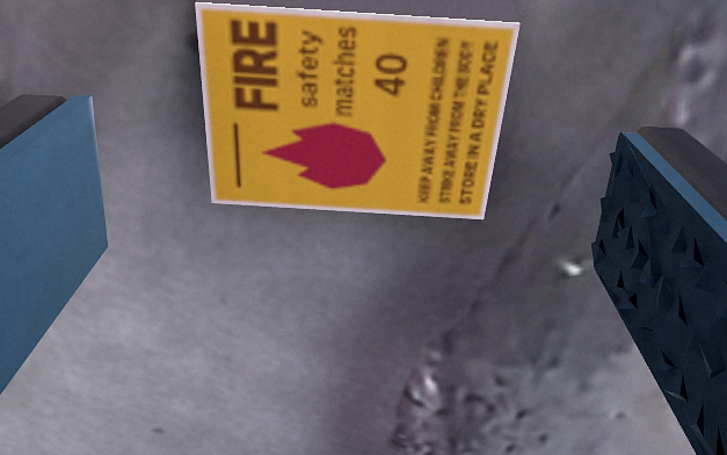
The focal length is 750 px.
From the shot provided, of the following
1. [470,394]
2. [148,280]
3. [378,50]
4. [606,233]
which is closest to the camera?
[606,233]

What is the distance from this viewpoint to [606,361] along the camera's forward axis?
0.177 meters

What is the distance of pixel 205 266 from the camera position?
16.2cm

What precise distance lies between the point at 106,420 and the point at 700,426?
0.543 ft

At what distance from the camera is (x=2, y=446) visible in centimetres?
20.2

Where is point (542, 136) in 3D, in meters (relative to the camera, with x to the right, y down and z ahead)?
(0.034, -0.017, 0.141)

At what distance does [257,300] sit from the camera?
168 millimetres

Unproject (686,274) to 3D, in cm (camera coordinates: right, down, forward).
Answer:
(3.0, 0.4, 6.9)

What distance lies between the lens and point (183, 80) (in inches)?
5.33

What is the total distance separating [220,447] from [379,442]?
43 millimetres

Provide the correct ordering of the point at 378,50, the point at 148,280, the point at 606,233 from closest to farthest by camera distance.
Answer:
the point at 606,233 → the point at 378,50 → the point at 148,280

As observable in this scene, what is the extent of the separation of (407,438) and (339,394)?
0.024 metres

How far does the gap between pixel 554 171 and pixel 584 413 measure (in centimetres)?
7.5

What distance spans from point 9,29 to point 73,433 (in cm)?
11.3

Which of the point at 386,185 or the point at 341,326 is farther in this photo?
the point at 341,326

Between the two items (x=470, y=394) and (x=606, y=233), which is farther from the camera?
(x=470, y=394)

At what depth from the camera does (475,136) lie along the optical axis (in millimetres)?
122

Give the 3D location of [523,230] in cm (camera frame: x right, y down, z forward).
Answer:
(3.3, 0.1, 15.4)

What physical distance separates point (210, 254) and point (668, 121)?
95 millimetres

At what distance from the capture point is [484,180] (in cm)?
12.8

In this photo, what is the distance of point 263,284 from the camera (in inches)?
6.51

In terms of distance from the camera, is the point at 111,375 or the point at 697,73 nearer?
the point at 697,73

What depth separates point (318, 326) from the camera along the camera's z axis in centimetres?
17.3
